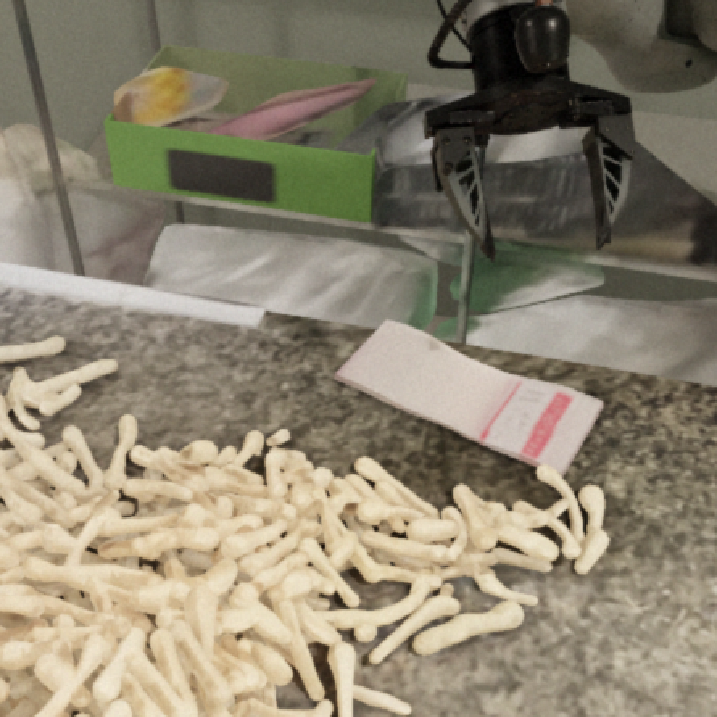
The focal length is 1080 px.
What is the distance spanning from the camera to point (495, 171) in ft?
5.048

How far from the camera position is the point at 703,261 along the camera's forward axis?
5.177 feet

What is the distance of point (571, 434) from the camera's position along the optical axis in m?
0.928

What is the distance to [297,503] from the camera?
83.1 cm

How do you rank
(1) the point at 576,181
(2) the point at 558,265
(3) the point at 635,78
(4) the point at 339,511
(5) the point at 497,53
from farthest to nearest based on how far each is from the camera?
(2) the point at 558,265
(1) the point at 576,181
(3) the point at 635,78
(4) the point at 339,511
(5) the point at 497,53

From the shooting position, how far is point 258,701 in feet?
2.300

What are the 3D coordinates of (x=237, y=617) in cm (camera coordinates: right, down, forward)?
(-8.1, 17.5, 72.0)

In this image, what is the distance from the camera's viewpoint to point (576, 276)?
164.8 centimetres

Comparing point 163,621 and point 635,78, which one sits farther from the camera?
point 635,78

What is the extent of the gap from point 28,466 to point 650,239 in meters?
1.011

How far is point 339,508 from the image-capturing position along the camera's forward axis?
0.850m

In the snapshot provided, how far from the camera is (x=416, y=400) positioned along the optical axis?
0.955 meters

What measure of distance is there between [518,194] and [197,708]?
3.441 feet

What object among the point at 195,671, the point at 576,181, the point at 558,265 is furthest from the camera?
the point at 558,265

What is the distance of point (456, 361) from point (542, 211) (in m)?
0.634

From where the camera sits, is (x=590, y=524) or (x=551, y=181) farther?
(x=551, y=181)

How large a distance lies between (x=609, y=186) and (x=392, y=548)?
0.310 metres

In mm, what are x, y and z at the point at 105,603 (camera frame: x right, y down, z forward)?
(-176, 170, 738)

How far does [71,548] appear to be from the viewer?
77.7 cm

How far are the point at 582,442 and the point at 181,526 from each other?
1.169 feet

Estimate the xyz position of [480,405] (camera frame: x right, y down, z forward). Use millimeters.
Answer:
(107, 41, 955)

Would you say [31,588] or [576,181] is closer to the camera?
[31,588]

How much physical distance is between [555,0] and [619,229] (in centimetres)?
80.9
